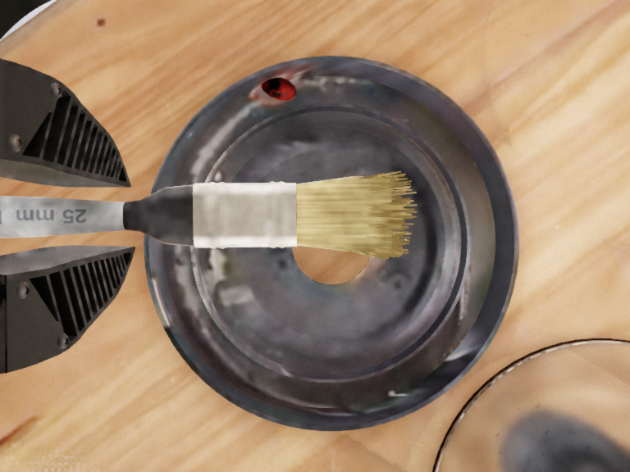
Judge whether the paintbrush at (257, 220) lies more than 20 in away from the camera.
No
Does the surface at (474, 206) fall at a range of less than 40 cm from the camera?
Yes
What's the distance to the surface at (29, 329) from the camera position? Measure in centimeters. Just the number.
13
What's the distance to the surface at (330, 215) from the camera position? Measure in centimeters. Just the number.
18
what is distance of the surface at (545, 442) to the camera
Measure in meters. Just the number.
0.19
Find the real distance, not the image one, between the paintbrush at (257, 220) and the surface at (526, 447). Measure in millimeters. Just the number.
131
